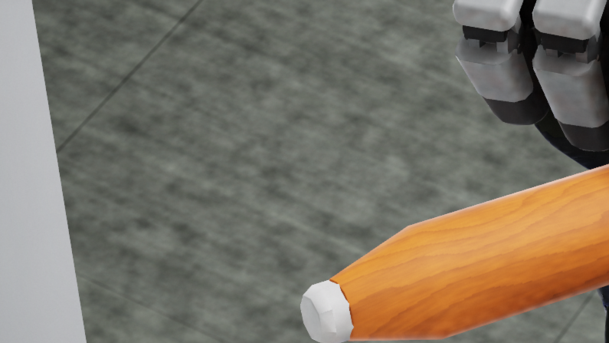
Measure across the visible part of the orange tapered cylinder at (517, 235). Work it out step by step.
Actual size ≈ 2.7 cm
Edges: (505, 195), (540, 307)
Apparent size = √((540 − 505)² + (307 − 195)²) = 117 px
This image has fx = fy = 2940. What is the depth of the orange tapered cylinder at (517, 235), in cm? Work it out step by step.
Depth = focal length × actual size / apparent size = 2940 × 2.7 / 117 = 67.8 cm
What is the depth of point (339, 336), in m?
0.655
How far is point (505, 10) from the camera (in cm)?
72.7
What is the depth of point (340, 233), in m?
2.584
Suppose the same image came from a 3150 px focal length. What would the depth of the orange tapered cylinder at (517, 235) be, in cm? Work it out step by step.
Depth = focal length × actual size / apparent size = 3150 × 2.7 / 117 = 72.7 cm
